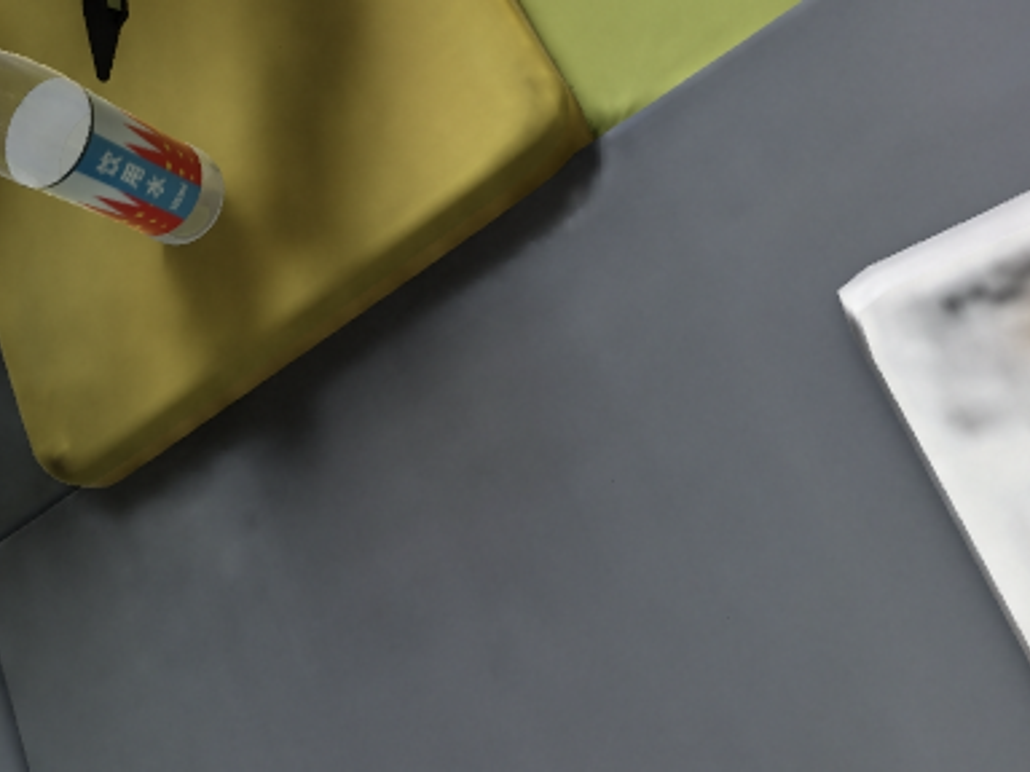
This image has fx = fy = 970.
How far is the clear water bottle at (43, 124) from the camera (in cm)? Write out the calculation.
Real span ≈ 6.3 cm
Edges: (15, 181), (67, 78)
Span in pixels = sqrt((67 - 15)^2 + (181 - 78)^2) = 115 px
Distance = focal length * real span / span in pixels = 970 * 6.3 / 115 = 53.1 cm
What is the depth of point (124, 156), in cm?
55.8
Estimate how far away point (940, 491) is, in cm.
46.3
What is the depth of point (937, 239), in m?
0.482
